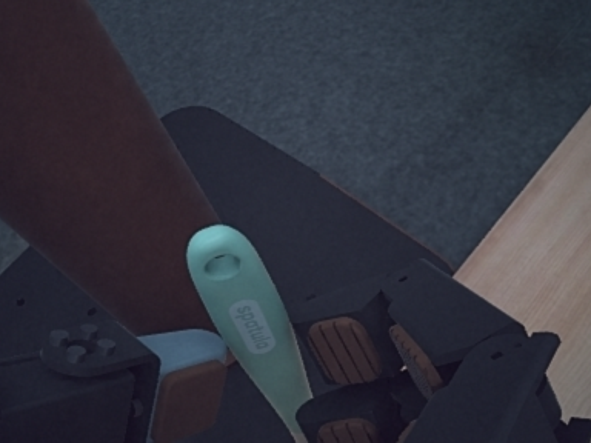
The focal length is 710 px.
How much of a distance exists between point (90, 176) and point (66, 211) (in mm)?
37

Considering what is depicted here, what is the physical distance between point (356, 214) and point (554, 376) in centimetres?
48.2

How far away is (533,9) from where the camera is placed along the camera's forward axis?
1371 mm

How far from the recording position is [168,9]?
1.582 meters

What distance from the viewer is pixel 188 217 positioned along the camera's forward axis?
0.649m

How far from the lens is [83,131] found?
48.8 centimetres

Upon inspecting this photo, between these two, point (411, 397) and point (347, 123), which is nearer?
point (411, 397)

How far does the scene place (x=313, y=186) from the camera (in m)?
0.942

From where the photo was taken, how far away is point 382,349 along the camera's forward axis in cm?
16.8

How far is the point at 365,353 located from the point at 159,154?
44.2 cm

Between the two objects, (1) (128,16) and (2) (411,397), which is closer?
(2) (411,397)

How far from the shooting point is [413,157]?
126.5 centimetres

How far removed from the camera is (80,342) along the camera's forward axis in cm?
15.3

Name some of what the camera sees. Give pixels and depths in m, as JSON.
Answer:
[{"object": "teal handled spatula", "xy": [268, 357], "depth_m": 0.187}]

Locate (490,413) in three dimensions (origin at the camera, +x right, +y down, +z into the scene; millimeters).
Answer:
(30, 29, 109)

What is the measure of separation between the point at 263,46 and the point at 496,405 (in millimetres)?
1416

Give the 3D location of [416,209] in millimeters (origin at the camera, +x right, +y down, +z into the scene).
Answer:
(205, -20, 1213)

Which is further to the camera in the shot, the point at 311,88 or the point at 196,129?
the point at 311,88
